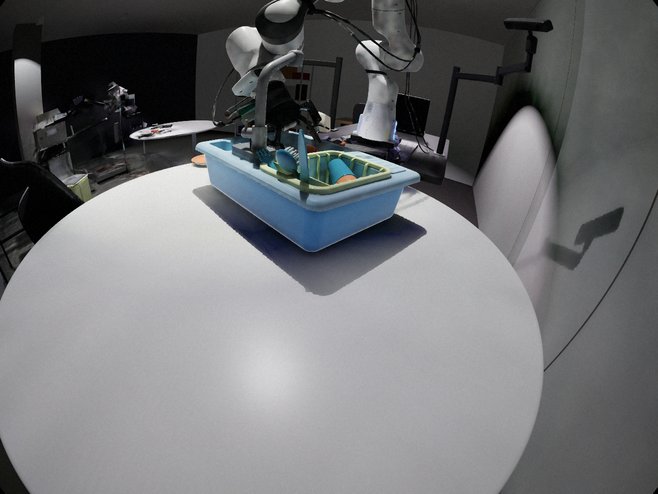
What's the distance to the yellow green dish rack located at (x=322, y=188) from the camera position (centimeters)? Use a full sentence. The picture puts the yellow green dish rack located at (x=322, y=188) at a depth of 33.8 cm.
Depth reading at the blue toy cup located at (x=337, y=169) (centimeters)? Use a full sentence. In this image, the depth of the blue toy cup located at (x=337, y=169) is roughly 46.9 cm.
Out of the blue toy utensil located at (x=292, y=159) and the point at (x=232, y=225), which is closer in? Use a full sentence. Comparing how far the blue toy utensil located at (x=292, y=159) and the point at (x=232, y=225) are from the camera, the nearer is the blue toy utensil located at (x=292, y=159).
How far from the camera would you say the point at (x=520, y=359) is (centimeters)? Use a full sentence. Along the camera's viewing axis, the point at (x=520, y=359) is 26.3 cm out.
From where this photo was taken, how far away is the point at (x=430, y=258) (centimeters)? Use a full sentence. Seen from the camera, the point at (x=430, y=258) lies at a depth of 42.9 cm.
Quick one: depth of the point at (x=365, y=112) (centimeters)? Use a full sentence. The z-distance from the camera to the point at (x=365, y=112) is 96.8 cm.
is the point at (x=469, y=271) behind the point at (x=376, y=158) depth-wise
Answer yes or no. No
